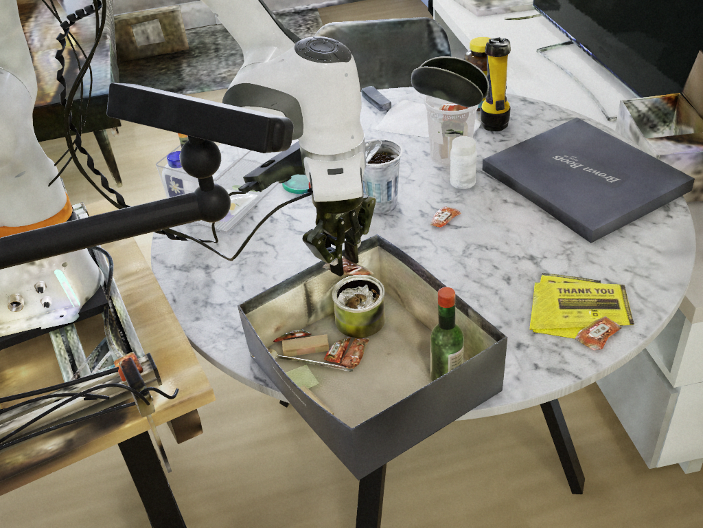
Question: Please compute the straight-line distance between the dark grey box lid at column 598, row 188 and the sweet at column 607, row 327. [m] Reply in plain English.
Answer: Looks like 0.37 m.

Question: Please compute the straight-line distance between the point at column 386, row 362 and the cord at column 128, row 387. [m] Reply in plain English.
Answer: Looks like 0.40 m.

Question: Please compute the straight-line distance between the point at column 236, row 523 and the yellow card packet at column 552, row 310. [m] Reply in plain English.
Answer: Looks like 1.01 m.

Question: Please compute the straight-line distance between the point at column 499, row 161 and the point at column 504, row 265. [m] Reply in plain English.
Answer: Looks like 0.31 m.

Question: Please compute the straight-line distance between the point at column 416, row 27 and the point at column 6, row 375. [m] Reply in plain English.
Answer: Looks like 1.47 m.

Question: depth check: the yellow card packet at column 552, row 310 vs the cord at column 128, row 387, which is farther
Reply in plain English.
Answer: I think the yellow card packet.

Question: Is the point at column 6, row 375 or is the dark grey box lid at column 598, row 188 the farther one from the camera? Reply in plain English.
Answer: The dark grey box lid at column 598, row 188 is the more distant one.

